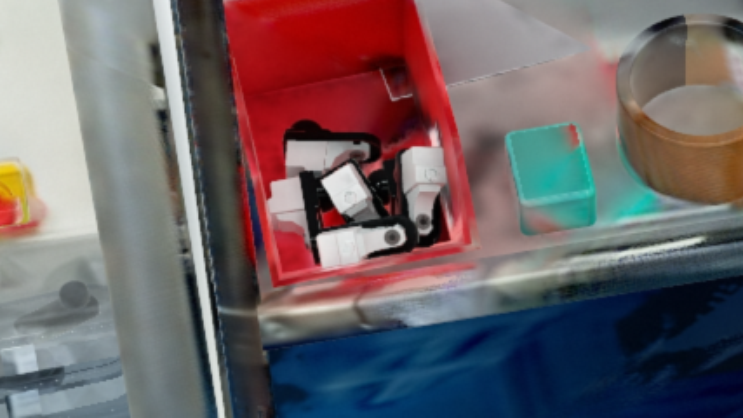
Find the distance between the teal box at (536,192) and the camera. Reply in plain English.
The teal box at (536,192) appears at a camera distance of 2.11 m.

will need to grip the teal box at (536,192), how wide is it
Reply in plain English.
For the teal box at (536,192), the width is 0.04 m.

